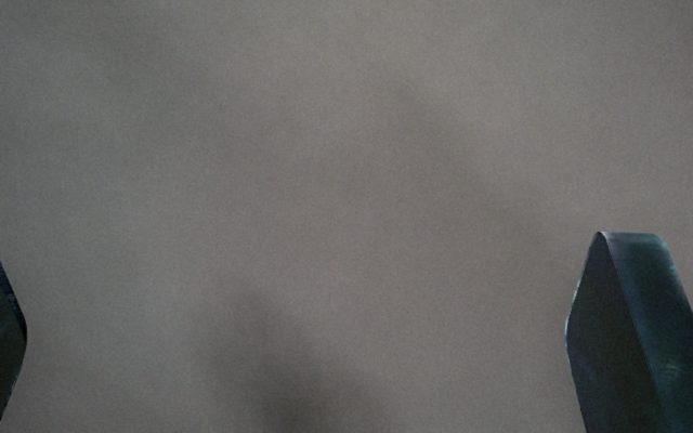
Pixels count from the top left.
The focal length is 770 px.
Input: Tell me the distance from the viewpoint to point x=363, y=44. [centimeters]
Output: 15.0 centimeters
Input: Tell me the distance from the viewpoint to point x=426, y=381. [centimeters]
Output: 14.3 centimeters
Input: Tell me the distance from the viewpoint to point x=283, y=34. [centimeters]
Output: 15.1 centimeters
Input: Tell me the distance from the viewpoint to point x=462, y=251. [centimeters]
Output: 14.5 centimeters
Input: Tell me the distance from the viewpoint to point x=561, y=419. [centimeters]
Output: 14.2 centimeters
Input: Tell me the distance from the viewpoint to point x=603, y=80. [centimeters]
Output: 14.8 centimeters
